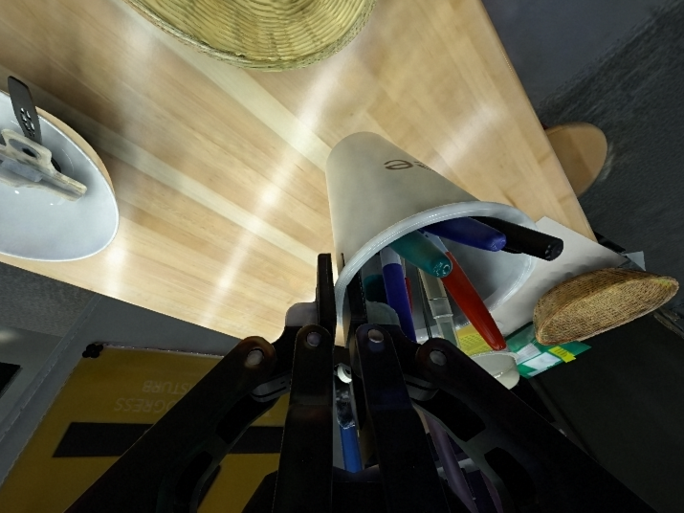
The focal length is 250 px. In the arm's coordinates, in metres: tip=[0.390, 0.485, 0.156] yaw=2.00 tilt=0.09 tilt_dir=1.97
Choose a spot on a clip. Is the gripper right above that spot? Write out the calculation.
Clip: at (26, 156)
Going straight down, the gripper lands at: (310, 138)
Error right in the image ≈ -0.259 m
Error up in the image ≈ 0.004 m
Image right, in the arm's axes = (cos(yaw), sin(yaw)) = (cos(2.00), sin(2.00)) = (-0.416, 0.909)
Image up, in the arm's axes = (-sin(yaw), cos(yaw)) = (-0.909, -0.416)
Move = error right × image right + error up × image up = -0.259 × (-0.416, 0.909) + 0.004 × (-0.909, -0.416) = (0.104, -0.237) m
Goal = tip + move = (0.390, 0.485) + (0.104, -0.237) = (0.494, 0.248) m
Distance to move = √(0.104² + (-0.237)²) = 0.259 m
Lined up (within 0.02 m)? 0.259 ≥ 0.02, so no
